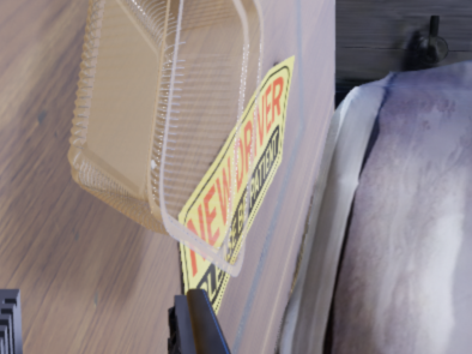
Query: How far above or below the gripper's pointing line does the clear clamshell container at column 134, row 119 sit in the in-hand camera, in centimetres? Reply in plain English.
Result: The clear clamshell container is 1.7 centimetres up.
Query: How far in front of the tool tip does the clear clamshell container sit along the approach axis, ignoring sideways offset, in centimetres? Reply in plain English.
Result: About 13.3 centimetres along the axis.
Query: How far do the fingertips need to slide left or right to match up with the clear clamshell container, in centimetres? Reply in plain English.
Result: 0.8 centimetres to the right, approximately.
